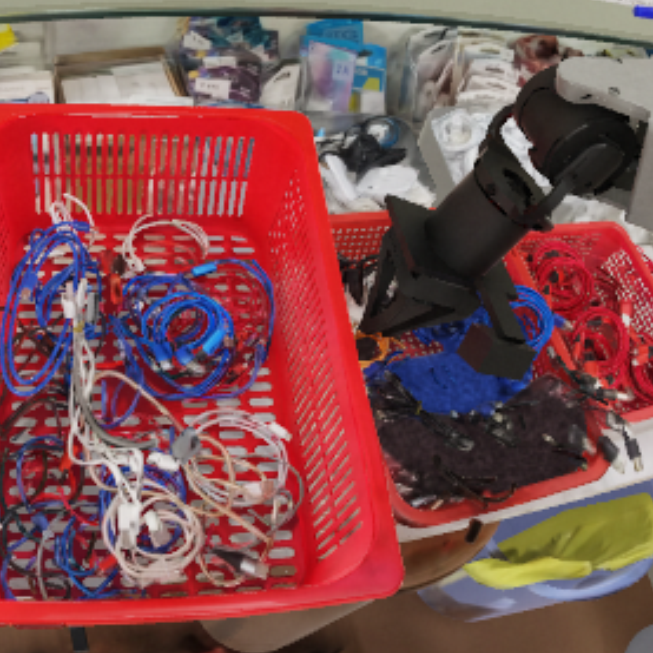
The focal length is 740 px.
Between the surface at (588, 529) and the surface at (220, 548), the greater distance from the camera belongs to the surface at (588, 529).
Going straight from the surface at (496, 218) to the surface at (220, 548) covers 298 millimeters.
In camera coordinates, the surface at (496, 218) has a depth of 456 millimeters.
